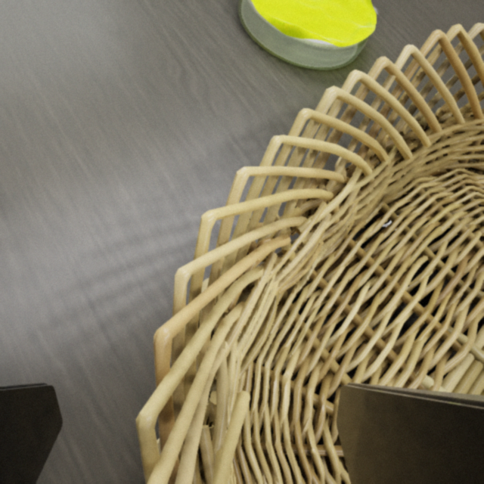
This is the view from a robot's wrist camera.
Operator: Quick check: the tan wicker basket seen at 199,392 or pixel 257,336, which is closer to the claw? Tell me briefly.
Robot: Looks like the tan wicker basket.
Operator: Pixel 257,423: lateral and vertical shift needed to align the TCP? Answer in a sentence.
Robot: You'd go 0.015 meters right and 0.048 meters down.
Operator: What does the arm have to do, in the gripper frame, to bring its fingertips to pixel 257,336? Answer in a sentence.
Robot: You'd move 0.015 meters right, 0.028 meters down and 0.058 meters forward.
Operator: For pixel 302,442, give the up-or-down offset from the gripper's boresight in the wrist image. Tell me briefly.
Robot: 0.053 meters down relative to the gripper axis.
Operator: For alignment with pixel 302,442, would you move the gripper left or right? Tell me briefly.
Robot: Going by the photo, right.
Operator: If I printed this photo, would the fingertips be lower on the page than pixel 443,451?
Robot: No.
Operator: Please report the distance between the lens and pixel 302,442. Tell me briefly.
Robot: Estimated at 0.143 meters.
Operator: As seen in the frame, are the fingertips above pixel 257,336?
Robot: No.
